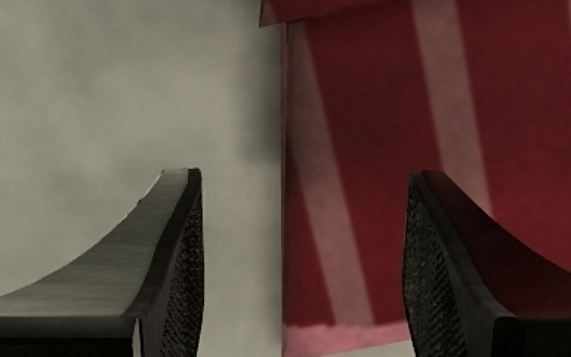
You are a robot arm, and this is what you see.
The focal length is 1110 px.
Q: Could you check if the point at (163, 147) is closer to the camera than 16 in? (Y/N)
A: Y
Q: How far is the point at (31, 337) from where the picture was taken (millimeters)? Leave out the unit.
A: 112
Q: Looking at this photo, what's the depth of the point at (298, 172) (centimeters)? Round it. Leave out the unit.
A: 20
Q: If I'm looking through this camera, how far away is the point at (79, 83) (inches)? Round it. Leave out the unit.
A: 8
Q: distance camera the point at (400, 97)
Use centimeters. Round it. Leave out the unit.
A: 20
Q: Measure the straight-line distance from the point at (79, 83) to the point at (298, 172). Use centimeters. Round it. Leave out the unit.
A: 4
